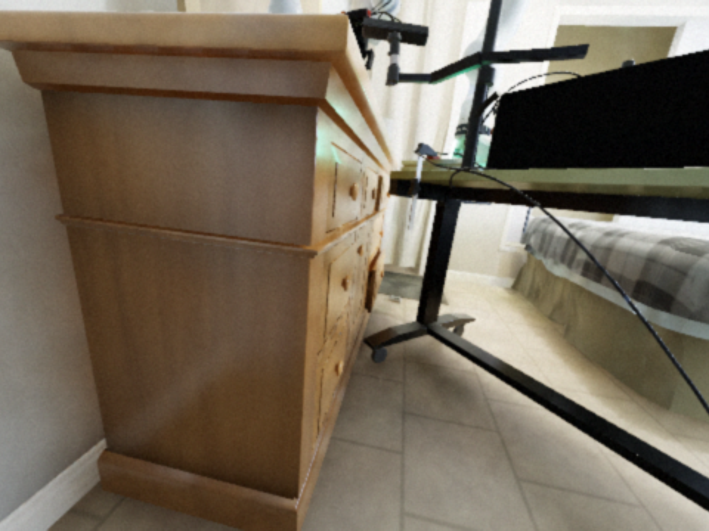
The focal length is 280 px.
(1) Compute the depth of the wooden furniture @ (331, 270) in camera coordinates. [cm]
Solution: About 55.1 centimetres.
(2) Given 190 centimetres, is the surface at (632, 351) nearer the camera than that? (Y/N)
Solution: Y.
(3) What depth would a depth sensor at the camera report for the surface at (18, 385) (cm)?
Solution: About 49.9 centimetres.
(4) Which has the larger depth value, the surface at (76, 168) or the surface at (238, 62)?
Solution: The surface at (76, 168), I'd say.
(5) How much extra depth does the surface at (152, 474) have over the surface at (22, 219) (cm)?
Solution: Just about 12.0 centimetres.
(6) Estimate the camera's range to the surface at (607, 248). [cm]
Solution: Roughly 121.0 centimetres.
